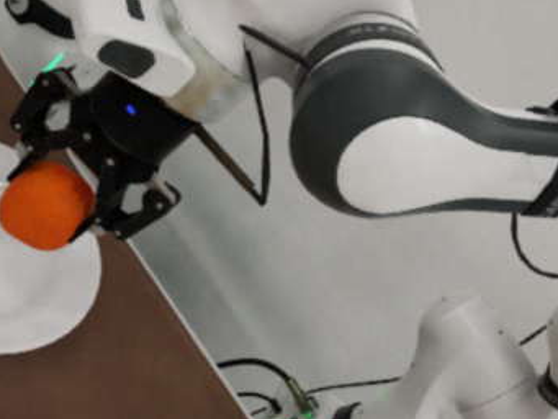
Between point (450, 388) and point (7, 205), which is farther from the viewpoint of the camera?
point (450, 388)

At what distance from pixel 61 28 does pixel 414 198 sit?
0.677m

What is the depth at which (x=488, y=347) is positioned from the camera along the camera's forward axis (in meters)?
0.645

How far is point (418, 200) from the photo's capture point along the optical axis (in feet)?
0.958

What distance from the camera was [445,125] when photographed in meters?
0.267

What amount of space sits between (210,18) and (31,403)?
1.159ft

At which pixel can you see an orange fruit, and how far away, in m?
(48,223), 0.428 m

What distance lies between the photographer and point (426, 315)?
2.292 feet

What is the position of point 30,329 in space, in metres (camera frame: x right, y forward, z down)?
(-0.213, 0.461, 0.102)

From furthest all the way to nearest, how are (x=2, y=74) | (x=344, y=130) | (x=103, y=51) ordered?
1. (x=2, y=74)
2. (x=103, y=51)
3. (x=344, y=130)

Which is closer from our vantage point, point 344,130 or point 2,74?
point 344,130

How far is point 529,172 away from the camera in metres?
0.297

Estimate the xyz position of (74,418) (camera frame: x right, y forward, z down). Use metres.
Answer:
(-0.180, 0.477, 0.182)

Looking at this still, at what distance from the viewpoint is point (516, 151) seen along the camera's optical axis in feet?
0.940

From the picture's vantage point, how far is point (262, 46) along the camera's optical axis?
325mm

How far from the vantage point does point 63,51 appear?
801 mm

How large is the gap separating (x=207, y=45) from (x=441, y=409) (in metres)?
0.581

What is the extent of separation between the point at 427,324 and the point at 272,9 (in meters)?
0.505
